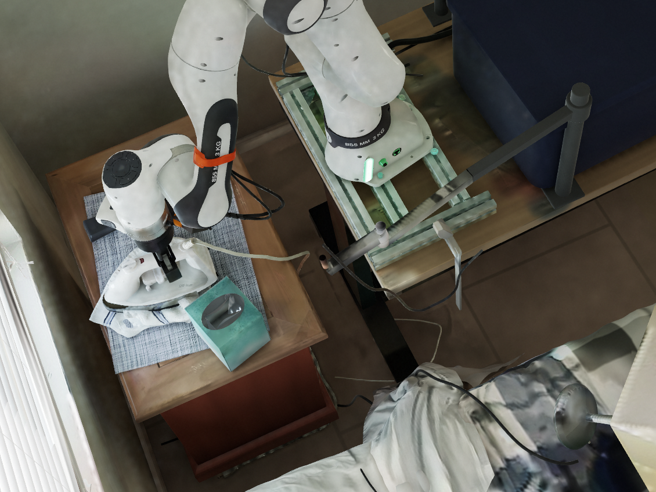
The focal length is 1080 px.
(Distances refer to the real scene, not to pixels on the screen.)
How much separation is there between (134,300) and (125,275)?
0.256ft

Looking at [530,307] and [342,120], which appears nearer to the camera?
[342,120]

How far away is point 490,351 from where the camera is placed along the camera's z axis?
110.35 inches

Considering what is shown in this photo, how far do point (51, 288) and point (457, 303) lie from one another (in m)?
0.89

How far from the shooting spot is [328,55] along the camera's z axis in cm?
183.9

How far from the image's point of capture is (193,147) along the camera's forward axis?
6.057 ft

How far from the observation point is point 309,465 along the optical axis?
2087 mm

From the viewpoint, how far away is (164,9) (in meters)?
2.58

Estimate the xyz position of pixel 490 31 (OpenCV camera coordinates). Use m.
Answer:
(0.312, -0.413, 2.062)

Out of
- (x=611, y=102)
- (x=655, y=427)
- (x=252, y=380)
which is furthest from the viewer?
(x=252, y=380)

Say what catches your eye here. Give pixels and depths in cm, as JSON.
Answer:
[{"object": "teal tissue box", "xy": [231, 324], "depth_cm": 209.4}, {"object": "iron power cord", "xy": [257, 256], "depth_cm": 218.6}]

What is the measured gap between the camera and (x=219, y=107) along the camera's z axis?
1680mm

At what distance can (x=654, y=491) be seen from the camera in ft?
5.63

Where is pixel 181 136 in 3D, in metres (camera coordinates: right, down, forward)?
(-0.252, -0.190, 1.856)

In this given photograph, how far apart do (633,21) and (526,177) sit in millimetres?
368

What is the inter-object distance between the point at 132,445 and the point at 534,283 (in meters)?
1.13

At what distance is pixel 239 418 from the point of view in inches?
98.04

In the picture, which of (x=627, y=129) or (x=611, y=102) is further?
(x=627, y=129)
